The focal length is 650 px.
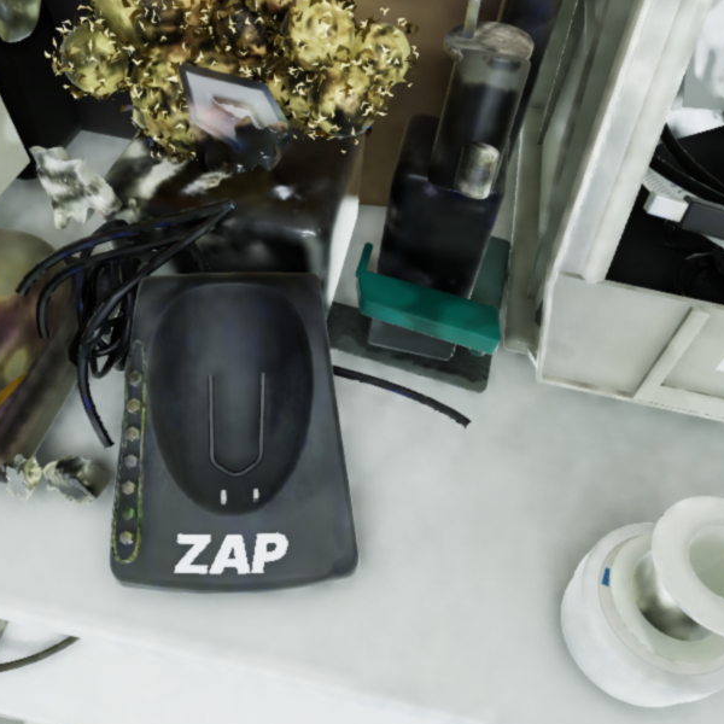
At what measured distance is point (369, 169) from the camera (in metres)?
0.355

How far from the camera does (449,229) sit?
0.258 metres

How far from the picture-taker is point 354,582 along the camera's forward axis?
9.45 inches

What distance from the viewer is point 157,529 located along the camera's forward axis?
220 millimetres

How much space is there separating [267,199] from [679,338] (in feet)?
0.531

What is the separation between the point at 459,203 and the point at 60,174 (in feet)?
0.485

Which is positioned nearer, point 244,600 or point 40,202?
point 244,600

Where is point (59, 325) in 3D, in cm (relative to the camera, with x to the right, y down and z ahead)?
(-12.3, -1.5, 26.2)

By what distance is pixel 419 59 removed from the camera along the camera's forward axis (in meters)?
0.307

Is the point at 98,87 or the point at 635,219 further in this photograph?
the point at 635,219

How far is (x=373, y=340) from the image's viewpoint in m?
0.295

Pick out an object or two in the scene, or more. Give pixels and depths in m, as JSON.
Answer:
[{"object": "microscope", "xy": [433, 321], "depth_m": 0.263}, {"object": "short white cylinder", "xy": [597, 654], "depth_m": 0.211}, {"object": "grey storage bin", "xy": [561, 256], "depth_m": 0.213}, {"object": "black charger", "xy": [231, 461], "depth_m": 0.233}]

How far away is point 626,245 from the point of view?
28.1 centimetres

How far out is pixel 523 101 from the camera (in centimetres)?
26.6

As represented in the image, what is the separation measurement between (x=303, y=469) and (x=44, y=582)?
0.101 m

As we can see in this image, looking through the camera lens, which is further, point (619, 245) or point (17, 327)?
point (619, 245)

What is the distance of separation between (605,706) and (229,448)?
157 millimetres

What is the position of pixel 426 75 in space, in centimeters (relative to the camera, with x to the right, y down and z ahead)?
(3.1, -13.9, 31.3)
